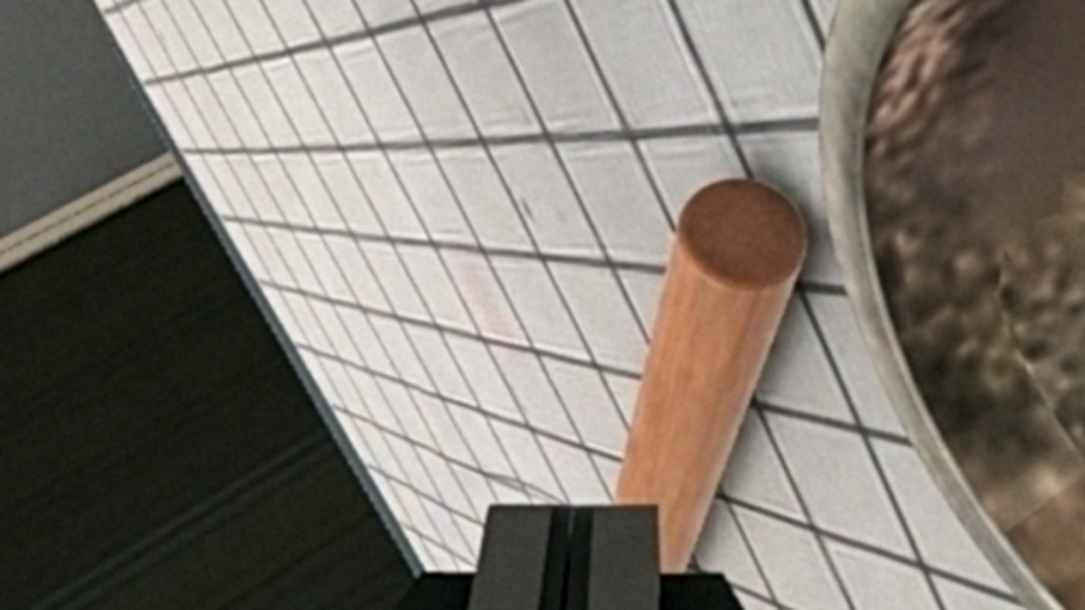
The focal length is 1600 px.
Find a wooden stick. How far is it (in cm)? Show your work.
Location: (691, 342)
Edges: (647, 353), (751, 392)
Size in pixels = √((751 − 647)² + (392 − 353)²) = 111 px
Real size ≈ 2.6 cm
Distance from the camera = focal length × real size / size in pixels = 1600 × 2.6 / 111 = 37.5 cm
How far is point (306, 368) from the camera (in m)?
0.876
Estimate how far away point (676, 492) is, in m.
0.419
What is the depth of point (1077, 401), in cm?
22.8
